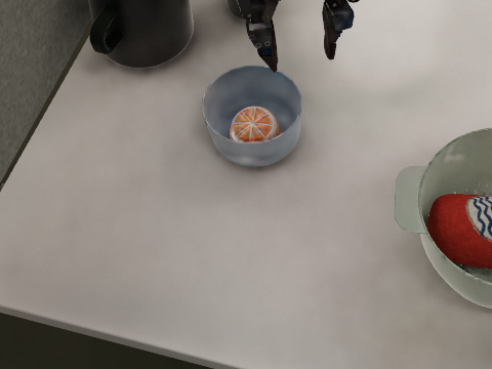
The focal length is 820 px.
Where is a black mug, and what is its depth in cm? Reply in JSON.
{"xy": [153, 12], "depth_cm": 94.1}
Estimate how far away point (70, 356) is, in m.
1.371
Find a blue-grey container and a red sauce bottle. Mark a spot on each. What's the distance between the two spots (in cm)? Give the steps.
Blue-grey container: at (218, 103), depth ≈ 95.1 cm
Red sauce bottle: at (455, 224), depth ≈ 79.4 cm
Offset across the image ≈ 27.5 cm
Depth offset = 95.1 − 79.4 = 15.7 cm
Straight-line distance = √(offset across the image² + depth offset²) = √(27.5² + 15.7²) = 31.7 cm
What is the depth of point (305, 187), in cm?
90.9
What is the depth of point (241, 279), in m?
0.842
